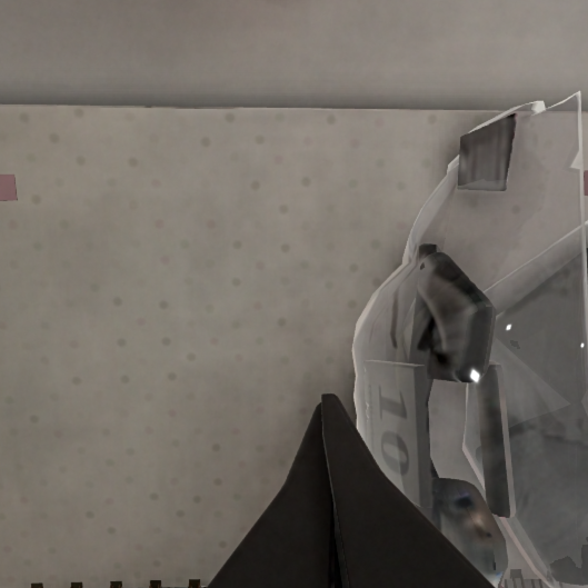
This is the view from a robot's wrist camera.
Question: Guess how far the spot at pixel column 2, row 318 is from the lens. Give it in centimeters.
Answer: 15.0 cm

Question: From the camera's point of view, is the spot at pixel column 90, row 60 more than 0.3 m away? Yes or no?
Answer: no

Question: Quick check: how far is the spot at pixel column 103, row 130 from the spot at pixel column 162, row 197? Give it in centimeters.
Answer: 2.2 cm

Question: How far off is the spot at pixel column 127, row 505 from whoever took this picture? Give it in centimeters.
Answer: 16.4 cm

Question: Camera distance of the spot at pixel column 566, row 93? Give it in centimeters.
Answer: 14.7 cm

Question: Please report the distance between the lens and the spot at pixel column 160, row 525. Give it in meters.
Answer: 0.165 m

